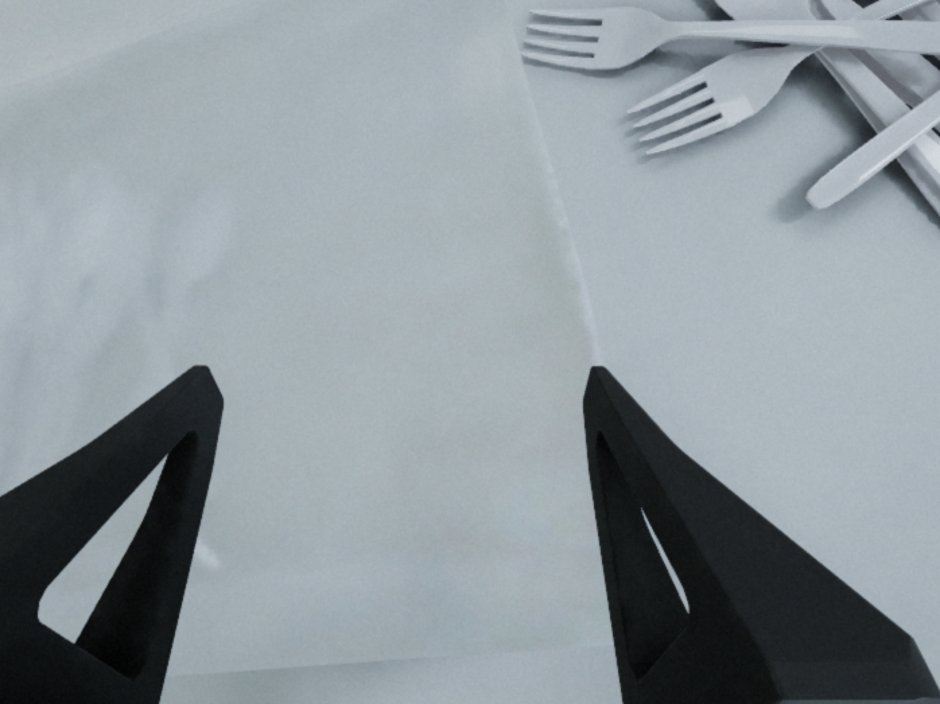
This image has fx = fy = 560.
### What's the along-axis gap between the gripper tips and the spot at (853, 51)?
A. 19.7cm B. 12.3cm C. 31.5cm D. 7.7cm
B

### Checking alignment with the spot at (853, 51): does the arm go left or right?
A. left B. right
B

